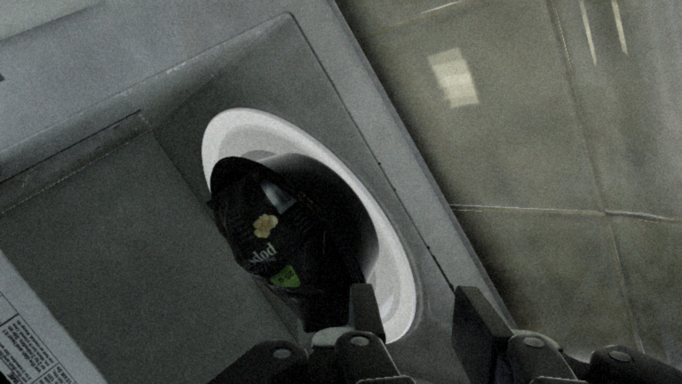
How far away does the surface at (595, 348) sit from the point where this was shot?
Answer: 39.7 cm.
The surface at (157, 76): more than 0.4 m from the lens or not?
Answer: No.
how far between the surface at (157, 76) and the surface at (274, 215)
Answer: 13.6 cm.
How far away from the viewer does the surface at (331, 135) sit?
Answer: 38.2 cm.
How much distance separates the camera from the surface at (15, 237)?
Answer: 51.5 cm.
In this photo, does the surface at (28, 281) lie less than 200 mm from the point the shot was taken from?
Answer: No.
